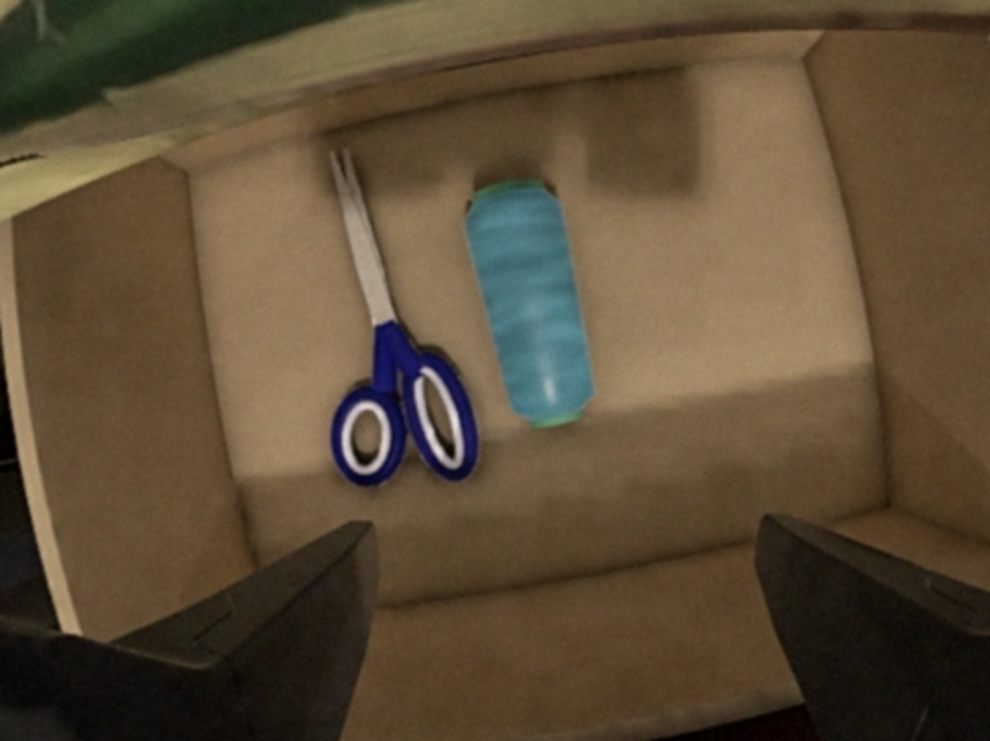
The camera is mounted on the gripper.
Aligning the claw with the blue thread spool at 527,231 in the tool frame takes zero centimetres to the left and four centimetres up.
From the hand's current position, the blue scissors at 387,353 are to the left.
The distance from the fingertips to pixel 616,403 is twenty-five centimetres.
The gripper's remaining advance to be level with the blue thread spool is twenty-two centimetres.
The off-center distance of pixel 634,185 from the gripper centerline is six centimetres to the right.
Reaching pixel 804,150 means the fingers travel sixteen centimetres to the right, ten centimetres up and twenty-eight centimetres forward.
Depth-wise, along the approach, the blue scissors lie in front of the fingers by twenty-four centimetres.
